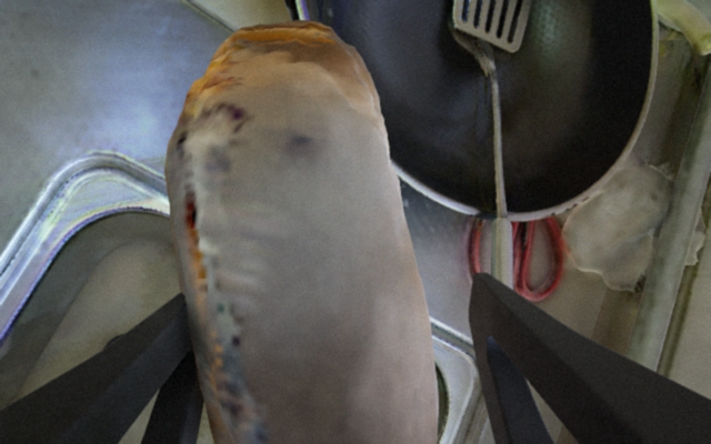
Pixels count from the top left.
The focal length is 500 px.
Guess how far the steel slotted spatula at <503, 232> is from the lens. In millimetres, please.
It's 326 millimetres away.
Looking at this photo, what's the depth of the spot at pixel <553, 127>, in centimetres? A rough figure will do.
Maybe 45 centimetres.
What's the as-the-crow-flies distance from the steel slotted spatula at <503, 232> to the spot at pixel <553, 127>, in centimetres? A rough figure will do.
About 18 centimetres, straight-line.
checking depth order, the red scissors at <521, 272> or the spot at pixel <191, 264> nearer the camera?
Closer: the spot at pixel <191, 264>
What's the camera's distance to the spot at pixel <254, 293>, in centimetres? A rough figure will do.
About 9 centimetres.
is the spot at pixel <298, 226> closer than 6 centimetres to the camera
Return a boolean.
false
